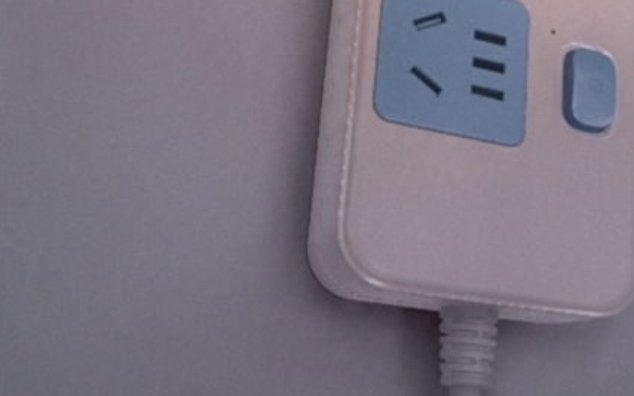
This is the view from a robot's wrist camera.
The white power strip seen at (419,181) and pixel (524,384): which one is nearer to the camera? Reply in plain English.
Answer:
Of the white power strip seen at (419,181) and pixel (524,384), the camera is closer to the white power strip seen at (419,181).
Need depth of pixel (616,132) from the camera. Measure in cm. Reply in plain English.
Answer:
Along the camera's viewing axis, pixel (616,132) is 17.0 cm out.
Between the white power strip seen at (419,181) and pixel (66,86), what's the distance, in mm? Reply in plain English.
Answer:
Measured in 3D, the distance from the white power strip seen at (419,181) to pixel (66,86) is 77 mm.
